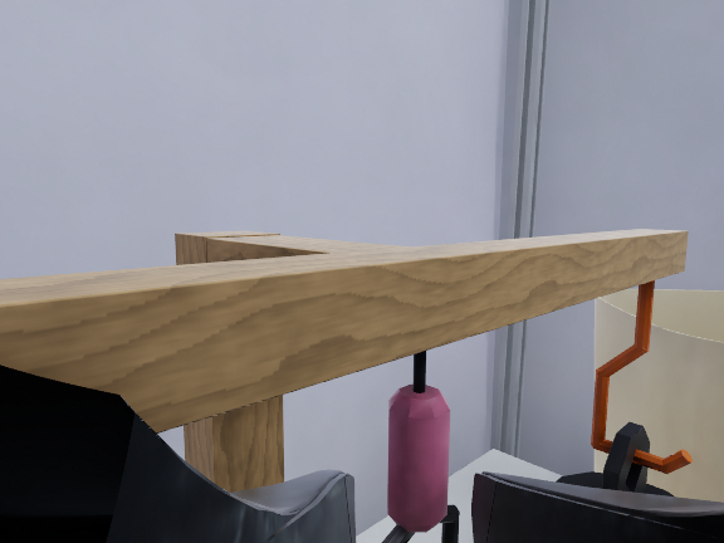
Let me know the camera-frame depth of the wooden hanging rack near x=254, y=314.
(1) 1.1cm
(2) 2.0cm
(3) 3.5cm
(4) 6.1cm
4
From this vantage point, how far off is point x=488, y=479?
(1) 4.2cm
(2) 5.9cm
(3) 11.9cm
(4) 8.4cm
4
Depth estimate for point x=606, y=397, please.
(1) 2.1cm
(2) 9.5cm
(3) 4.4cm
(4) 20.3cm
4
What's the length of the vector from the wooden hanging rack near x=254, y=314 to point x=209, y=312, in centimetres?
0.6cm
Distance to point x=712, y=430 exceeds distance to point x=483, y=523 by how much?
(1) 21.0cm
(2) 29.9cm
1
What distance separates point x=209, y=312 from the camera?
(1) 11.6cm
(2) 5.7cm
2
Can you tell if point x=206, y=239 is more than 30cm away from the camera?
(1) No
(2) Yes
1
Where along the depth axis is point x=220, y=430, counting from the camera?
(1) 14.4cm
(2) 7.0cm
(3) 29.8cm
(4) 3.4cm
1
